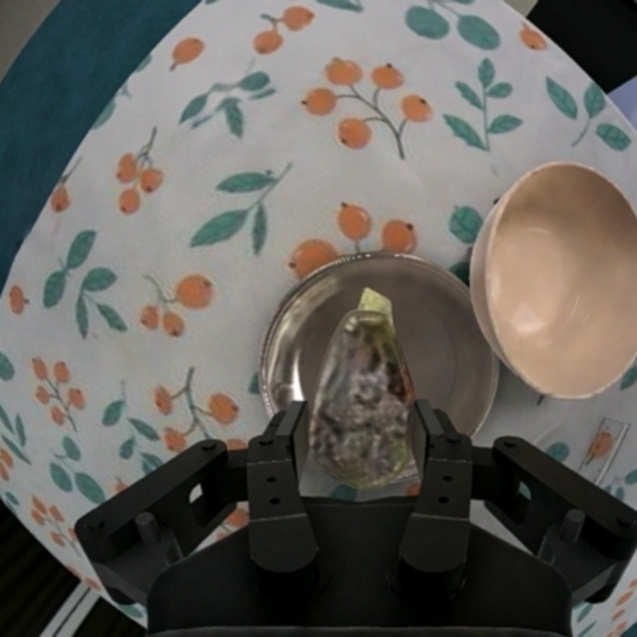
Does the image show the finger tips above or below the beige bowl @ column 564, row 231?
below

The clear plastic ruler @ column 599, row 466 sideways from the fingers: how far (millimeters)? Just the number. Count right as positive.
+199

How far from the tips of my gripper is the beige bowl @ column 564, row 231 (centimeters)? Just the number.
17.0

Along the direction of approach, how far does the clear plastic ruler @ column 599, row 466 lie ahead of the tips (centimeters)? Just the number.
6.7

